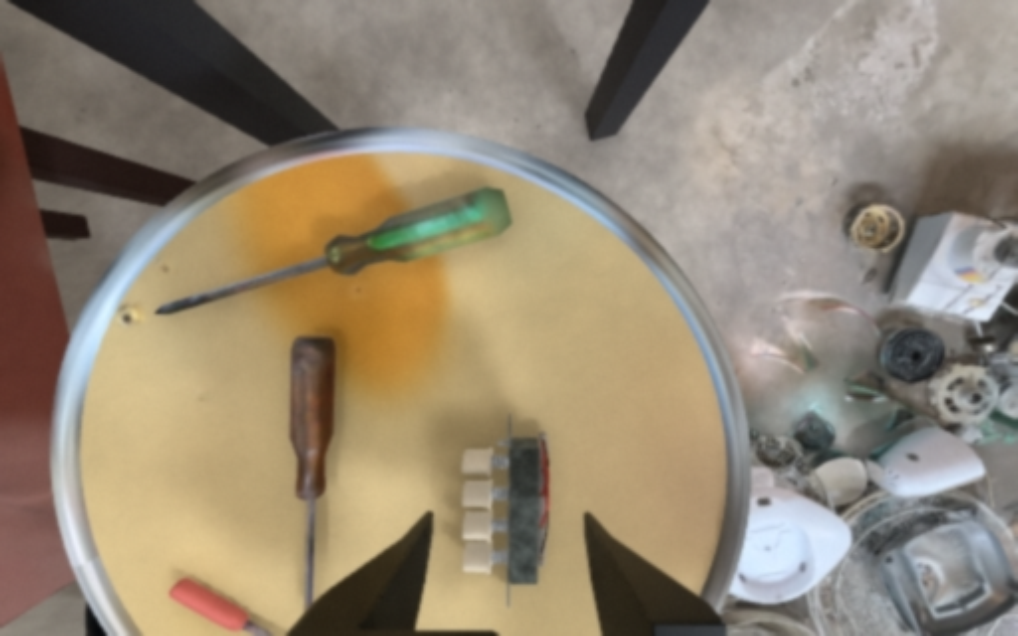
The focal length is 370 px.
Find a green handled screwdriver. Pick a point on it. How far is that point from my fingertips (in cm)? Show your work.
Where the fingertips would meet: at (509, 541), depth ≈ 17.6 cm
Green handled screwdriver: at (462, 227), depth ≈ 16.8 cm
Ahead = object depth - fingertip depth = 16.8 - 17.6 = -0.8 cm
Right of the fingertips ≈ -2.2 cm
Down from the fingertips ≈ -14.9 cm
Straight-line distance = √(ahead² + right² + down²) = √((-0.8)² + (-2.2)² + (-14.9)²) = 15.1 cm
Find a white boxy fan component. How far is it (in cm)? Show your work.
Location: (937, 259)
Opposite edges: (949, 315), (970, 215)
Apparent size = √((970 - 949)² + (315 - 215)²) = 102 px
Physical size ≈ 18.2 cm
Depth = focal length × physical size / apparent size = 370 × 18.2 / 102 = 66.0 cm
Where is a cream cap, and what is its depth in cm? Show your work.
Location: (842, 470)
Opposite edges: (823, 499), (847, 451)
Apparent size = √((847 - 823)² + (499 - 451)²) = 54 px
Physical size ≈ 11.0 cm
Depth = focal length × physical size / apparent size = 370 × 11.0 / 54 = 75.4 cm
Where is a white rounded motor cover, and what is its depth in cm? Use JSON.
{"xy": [907, 474], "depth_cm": 68.6}
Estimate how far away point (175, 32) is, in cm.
26.9
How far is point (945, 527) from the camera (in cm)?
72.6
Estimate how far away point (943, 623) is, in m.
0.716
